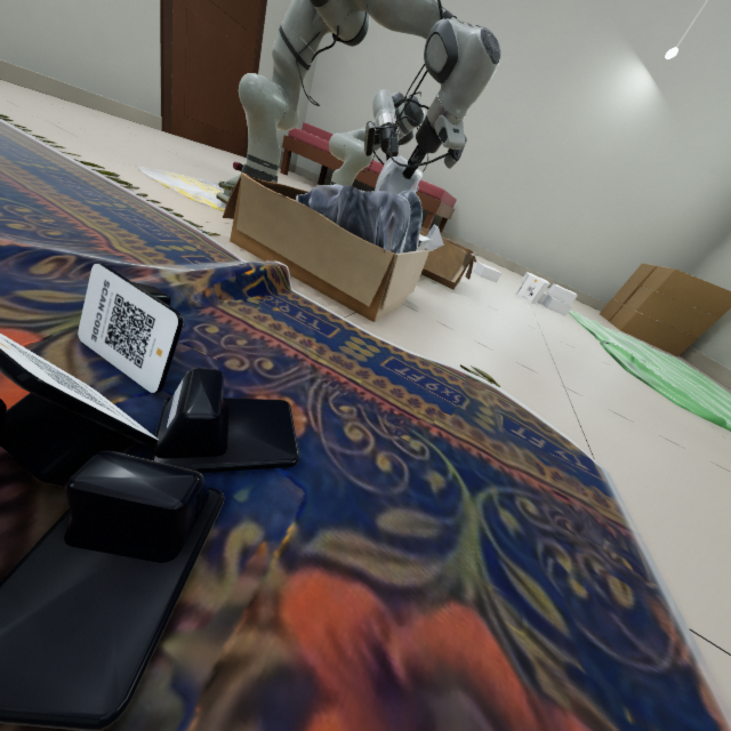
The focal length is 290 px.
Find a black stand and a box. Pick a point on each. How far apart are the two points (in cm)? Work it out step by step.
Black stand: at (194, 408), depth ≈ 25.9 cm
Box: at (529, 294), depth ≈ 193.8 cm
Difference across the image ≈ 133.3 cm
Depth difference = 193.8 - 25.9 = 167.9 cm
Straight-line distance = sqrt(difference across the image^2 + depth difference^2) = sqrt(133.3^2 + 167.9^2) = 214.4 cm
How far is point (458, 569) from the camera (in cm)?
28.9
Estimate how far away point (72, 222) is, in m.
0.597
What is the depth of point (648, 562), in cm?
38.7
